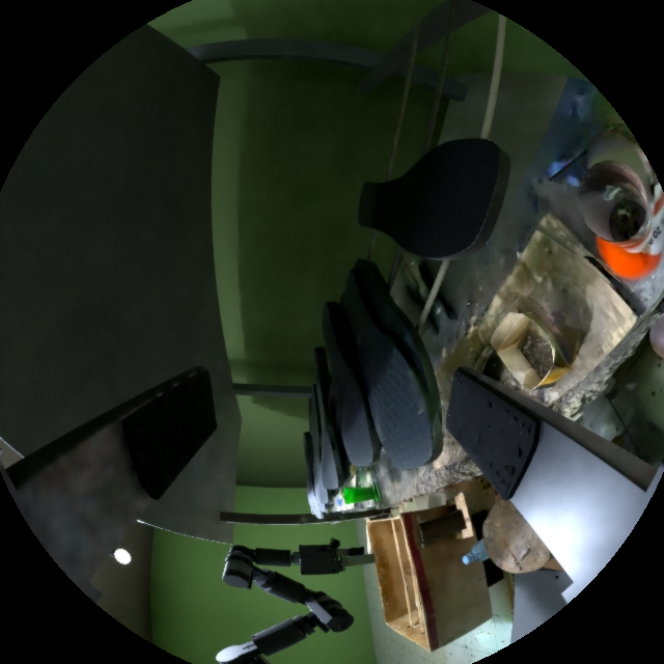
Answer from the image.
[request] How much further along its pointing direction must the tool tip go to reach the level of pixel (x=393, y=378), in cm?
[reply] Pixel (x=393, y=378): 10.8 cm.
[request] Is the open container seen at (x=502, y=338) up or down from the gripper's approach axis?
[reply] Go down.
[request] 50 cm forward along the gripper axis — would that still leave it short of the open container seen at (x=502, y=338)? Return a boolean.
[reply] false
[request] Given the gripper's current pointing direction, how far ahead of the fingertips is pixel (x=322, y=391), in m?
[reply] Looks like 0.298 m.
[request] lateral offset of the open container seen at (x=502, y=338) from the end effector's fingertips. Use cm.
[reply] Estimate: 22.4 cm right.
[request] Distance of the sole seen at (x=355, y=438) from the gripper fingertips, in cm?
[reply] 19.9 cm from the fingertips.
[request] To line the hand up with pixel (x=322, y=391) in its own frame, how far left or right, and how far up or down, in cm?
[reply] Go 1.6 cm left and 11.4 cm down.
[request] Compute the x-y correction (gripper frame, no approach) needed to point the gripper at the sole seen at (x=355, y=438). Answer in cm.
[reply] Move 2.6 cm right and 11.6 cm down.
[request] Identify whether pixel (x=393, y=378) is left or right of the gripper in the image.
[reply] That's right.
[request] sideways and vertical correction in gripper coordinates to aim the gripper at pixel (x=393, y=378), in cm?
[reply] It's 5.0 cm right and 2.7 cm down in the gripper's frame.
